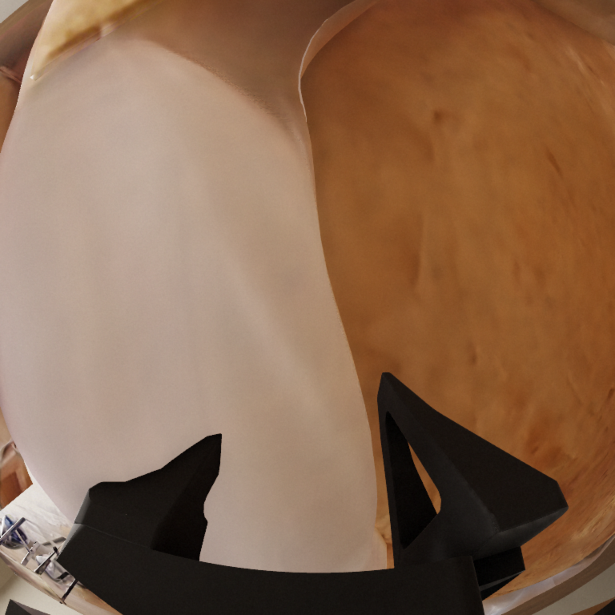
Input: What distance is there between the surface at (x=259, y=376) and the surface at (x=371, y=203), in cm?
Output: About 9 centimeters apart.
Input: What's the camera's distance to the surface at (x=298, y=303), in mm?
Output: 77 millimeters.
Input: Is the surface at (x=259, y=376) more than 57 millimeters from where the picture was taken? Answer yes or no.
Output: yes
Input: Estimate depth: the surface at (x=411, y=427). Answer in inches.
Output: Roughly 3 inches from the viewpoint.
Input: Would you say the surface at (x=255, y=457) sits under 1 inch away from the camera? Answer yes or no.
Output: no
